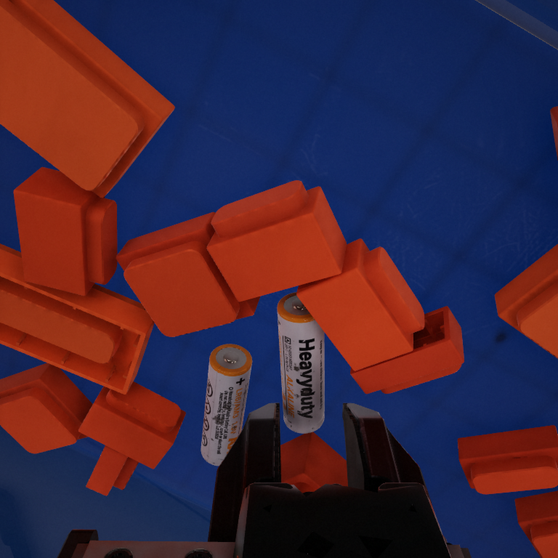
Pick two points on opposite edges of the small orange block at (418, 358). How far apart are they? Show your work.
Real size ≈ 3.2 cm
Edge pixels: (373, 392), (461, 327)
Size in the image = √((461 - 373)² + (392 - 327)²) = 109 px
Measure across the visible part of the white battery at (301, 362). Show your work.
Real size ≈ 1.3 cm
Edge pixels: (280, 364), (323, 361)
Size in the image = √((323 - 280)² + (364 - 361)²) = 43 px
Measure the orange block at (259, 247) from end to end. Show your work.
Real size ≈ 3.4 cm
Edge pixels: (215, 263), (336, 220)
Size in the image = √((336 - 215)² + (263 - 220)²) = 128 px
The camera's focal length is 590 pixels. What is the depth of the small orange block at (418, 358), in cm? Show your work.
Distance from the camera = focal length · real size / size in the image = 590 · 3.2 / 109 = 17.3 cm
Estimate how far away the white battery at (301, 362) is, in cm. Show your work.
Distance from the camera = focal length · real size / size in the image = 590 · 1.3 / 43 = 17.8 cm
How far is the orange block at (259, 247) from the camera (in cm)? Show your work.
Distance from the camera = focal length · real size / size in the image = 590 · 3.4 / 128 = 15.7 cm
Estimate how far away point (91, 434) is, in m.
0.21
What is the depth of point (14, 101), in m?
0.14
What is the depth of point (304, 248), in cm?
15.0
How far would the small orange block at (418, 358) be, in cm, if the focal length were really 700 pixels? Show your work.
Distance from the camera = focal length · real size / size in the image = 700 · 3.2 / 109 = 20.6 cm
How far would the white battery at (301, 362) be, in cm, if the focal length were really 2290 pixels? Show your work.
Distance from the camera = focal length · real size / size in the image = 2290 · 1.3 / 43 = 69.2 cm
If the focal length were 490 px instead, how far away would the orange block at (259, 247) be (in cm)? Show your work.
Distance from the camera = focal length · real size / size in the image = 490 · 3.4 / 128 = 13.0 cm
